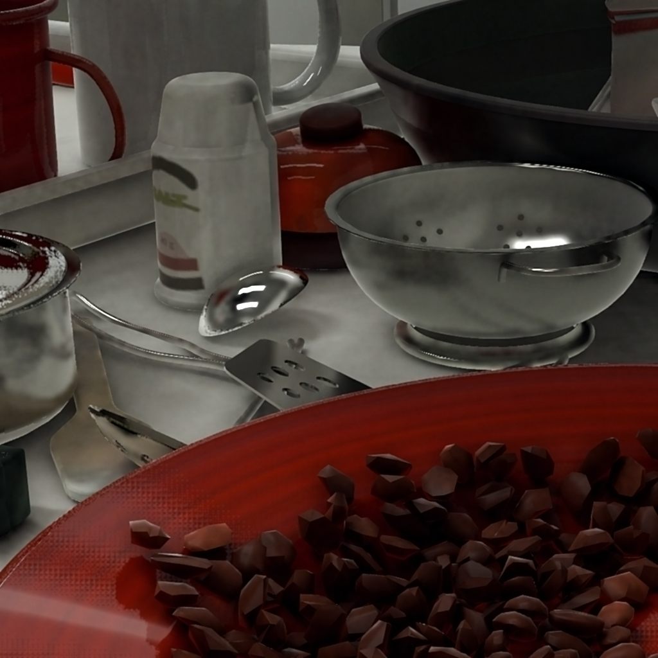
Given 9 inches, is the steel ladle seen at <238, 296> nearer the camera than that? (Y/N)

N.

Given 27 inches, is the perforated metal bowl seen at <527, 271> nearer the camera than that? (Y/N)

Y.

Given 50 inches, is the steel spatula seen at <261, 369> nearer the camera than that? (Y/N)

Y.

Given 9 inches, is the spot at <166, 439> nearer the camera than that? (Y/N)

N.

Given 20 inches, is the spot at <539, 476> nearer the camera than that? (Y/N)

Y.

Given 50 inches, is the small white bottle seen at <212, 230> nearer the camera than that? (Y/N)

Y.

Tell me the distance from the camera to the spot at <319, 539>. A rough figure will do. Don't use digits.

Fourteen inches.

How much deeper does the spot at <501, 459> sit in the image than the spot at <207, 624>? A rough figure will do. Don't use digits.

Two inches.

